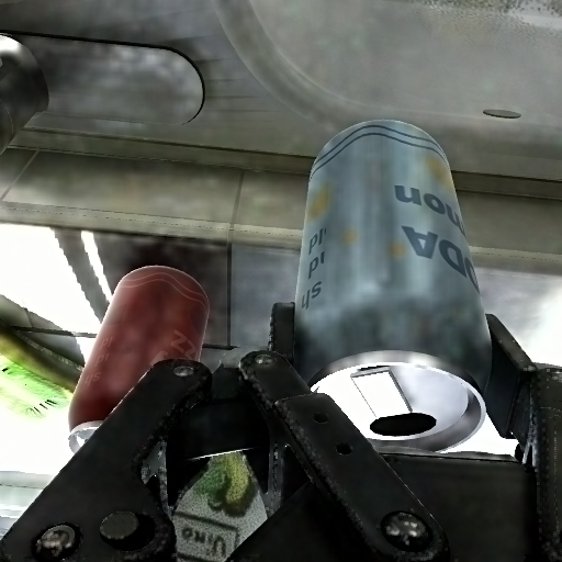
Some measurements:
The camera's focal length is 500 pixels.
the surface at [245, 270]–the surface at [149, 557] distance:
0.28 m
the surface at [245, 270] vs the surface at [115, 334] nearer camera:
The surface at [115, 334]
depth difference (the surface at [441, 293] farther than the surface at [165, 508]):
0.03 m
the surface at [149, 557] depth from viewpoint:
0.07 m
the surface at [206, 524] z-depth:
0.37 m
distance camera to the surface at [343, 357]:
0.13 m
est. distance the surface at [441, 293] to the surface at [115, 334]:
0.21 m
